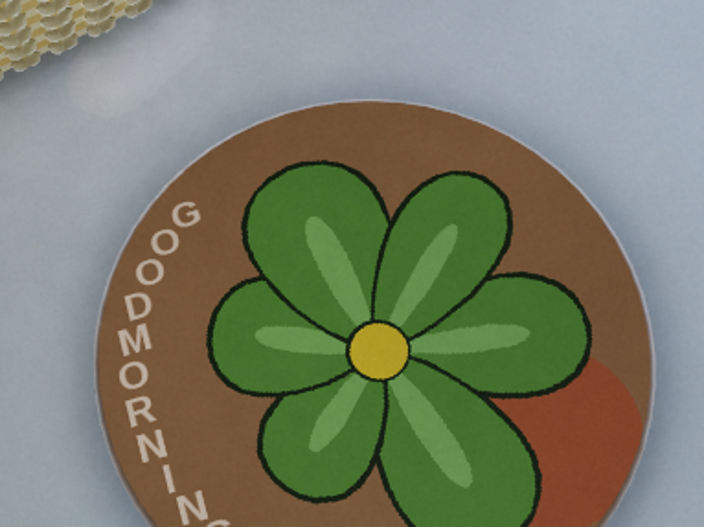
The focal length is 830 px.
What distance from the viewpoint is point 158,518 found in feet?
0.446

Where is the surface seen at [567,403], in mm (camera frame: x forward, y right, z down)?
(145, 36, 24)

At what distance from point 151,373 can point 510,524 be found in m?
0.066

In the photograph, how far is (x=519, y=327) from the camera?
0.149m

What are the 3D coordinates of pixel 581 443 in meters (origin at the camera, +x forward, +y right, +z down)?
(0.143, 0.038, 0.030)

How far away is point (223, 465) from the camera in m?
0.139

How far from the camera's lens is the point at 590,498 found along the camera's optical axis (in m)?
0.140

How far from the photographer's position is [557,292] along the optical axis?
0.152 m

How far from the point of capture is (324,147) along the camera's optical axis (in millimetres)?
160

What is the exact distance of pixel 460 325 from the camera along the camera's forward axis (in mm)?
149

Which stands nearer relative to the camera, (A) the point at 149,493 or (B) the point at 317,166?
(A) the point at 149,493

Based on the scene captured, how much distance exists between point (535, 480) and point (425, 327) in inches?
1.22

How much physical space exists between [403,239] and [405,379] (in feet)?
0.084

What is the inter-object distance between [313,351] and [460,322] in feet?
0.085

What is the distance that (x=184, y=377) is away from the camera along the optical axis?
14.4cm

